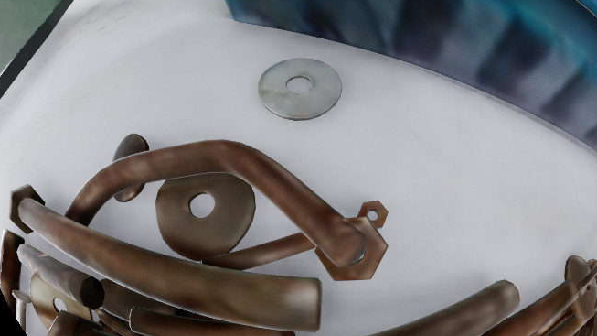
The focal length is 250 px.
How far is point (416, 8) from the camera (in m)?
0.068
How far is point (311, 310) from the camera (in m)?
0.029
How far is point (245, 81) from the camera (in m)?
0.082
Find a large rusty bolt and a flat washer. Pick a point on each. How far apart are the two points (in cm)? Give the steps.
Large rusty bolt: pixel (186, 283), depth: about 3.0 cm
Flat washer: pixel (305, 105), depth: about 7.4 cm
Difference in the image plane: about 3.6 cm
Depth difference = 7.4 - 3.0 = 4.4 cm
Total distance = sqrt(difference in the image plane^2 + depth difference^2) = sqrt(3.6^2 + 4.4^2) = 5.7 cm
